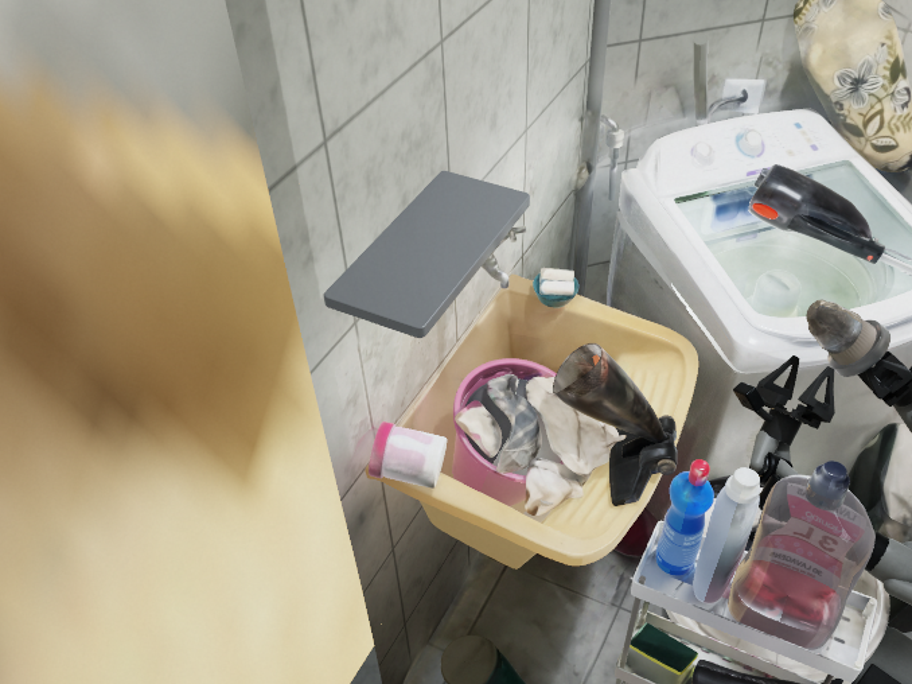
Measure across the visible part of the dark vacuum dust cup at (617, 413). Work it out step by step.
Physical size ~ 25.9 cm
Edge pixels: (582, 346), (650, 476)
Size in the image = sqrt((650 - 582)**2 + (476 - 346)**2) = 147 px
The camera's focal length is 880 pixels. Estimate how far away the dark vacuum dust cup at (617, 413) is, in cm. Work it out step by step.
Depth = focal length * physical size / size in the image = 880 * 25.9 / 147 = 155.0 cm
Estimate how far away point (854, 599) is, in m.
1.344
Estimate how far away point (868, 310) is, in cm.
173.1
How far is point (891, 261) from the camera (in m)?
1.775
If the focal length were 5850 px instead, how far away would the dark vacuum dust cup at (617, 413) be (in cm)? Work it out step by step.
Depth = focal length * physical size / size in the image = 5850 * 25.9 / 147 = 1030.7 cm
